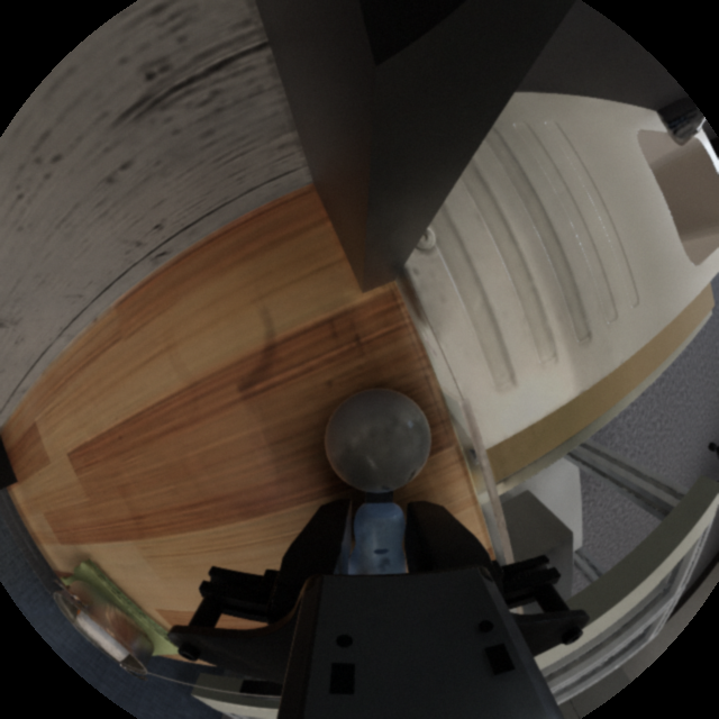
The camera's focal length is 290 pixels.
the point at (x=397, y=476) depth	3.3 inches
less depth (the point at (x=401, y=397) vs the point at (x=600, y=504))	the point at (x=401, y=397)
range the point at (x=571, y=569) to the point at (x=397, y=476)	20.5 inches
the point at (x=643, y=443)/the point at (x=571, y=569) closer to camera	the point at (x=571, y=569)
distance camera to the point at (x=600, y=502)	26.3 inches
